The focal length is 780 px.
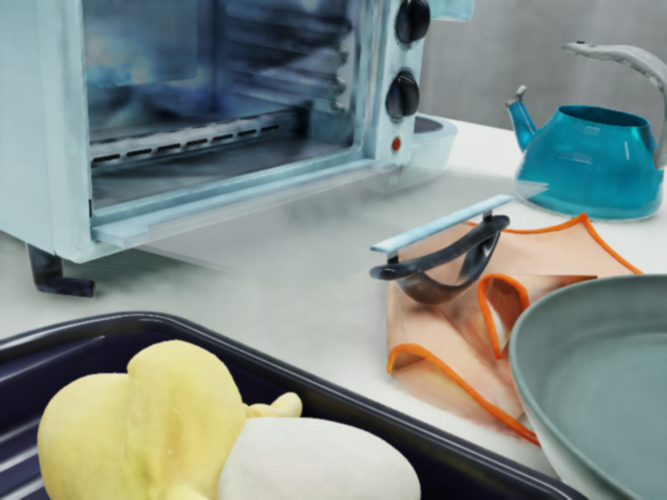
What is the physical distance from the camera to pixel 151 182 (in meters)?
0.468

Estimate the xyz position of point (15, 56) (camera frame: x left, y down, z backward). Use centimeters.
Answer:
(15.4, -9.4, -37.6)

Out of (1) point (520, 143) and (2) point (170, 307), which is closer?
(2) point (170, 307)

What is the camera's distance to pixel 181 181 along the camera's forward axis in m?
0.474

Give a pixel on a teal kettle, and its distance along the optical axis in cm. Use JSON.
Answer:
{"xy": [620, 161], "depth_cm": 61.1}

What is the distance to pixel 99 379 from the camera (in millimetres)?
249

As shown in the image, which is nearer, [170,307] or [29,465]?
[29,465]

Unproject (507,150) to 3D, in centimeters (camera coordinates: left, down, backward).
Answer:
(-18.7, -10.7, -83.4)

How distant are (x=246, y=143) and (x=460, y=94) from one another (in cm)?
67.5

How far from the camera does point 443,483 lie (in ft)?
0.883

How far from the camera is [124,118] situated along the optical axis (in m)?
0.599

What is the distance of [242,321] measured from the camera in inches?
16.30

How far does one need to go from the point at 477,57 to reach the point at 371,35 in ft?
2.064

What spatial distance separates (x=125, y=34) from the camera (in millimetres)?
577

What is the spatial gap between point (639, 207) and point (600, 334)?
10.13 inches

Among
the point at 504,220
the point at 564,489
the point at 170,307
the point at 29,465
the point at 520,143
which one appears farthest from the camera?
the point at 520,143

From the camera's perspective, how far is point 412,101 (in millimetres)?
581
